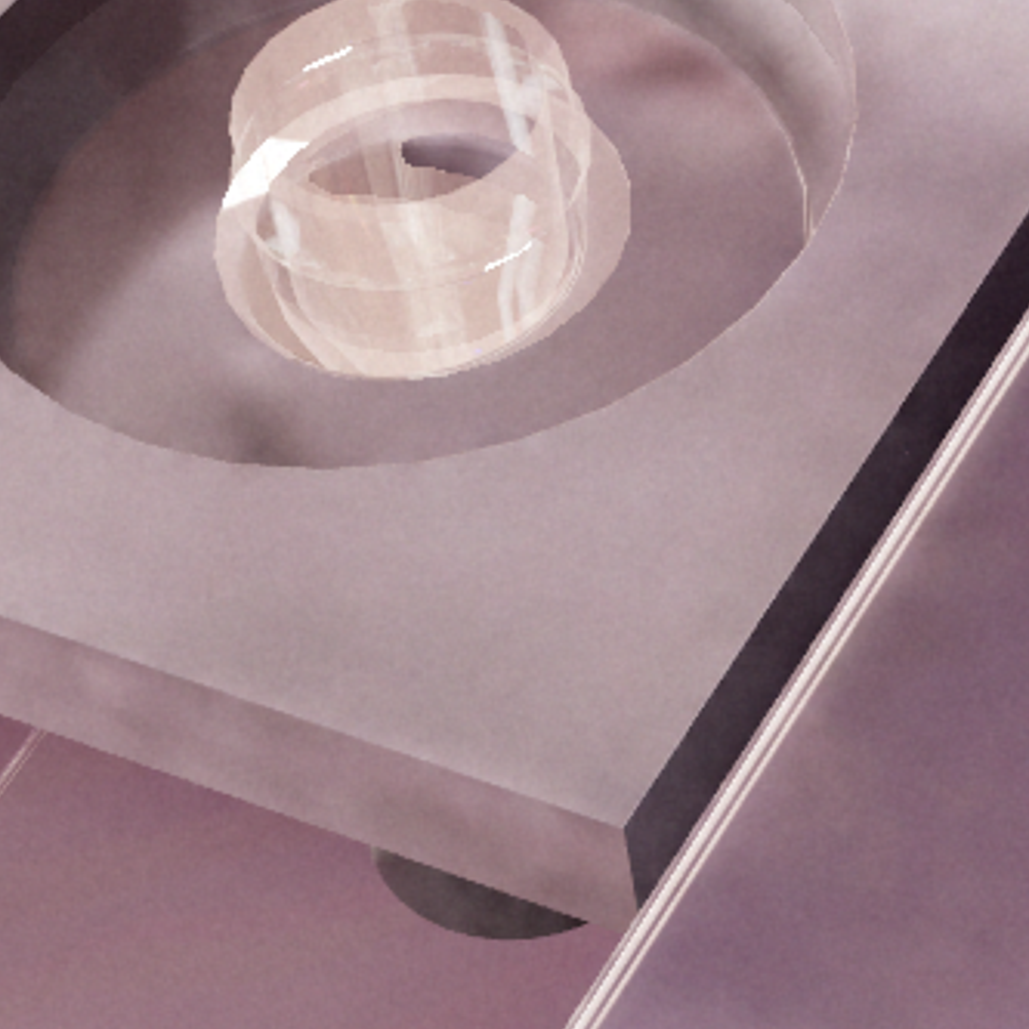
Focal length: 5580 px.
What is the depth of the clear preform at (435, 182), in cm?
41.7
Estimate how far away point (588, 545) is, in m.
0.376
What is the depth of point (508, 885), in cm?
37.1
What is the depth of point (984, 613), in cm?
36.6
